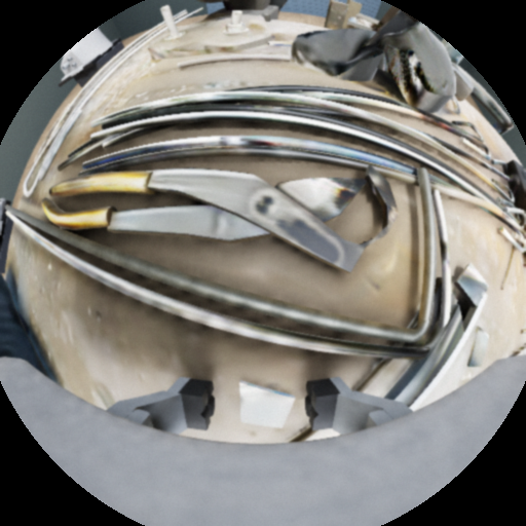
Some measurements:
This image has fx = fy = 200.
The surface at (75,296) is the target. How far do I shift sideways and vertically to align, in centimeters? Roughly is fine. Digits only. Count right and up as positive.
-12, 4
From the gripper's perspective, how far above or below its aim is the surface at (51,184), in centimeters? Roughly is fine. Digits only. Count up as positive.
13
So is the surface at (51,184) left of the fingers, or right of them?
left
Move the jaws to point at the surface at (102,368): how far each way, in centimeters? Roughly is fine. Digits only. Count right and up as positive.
-10, 0
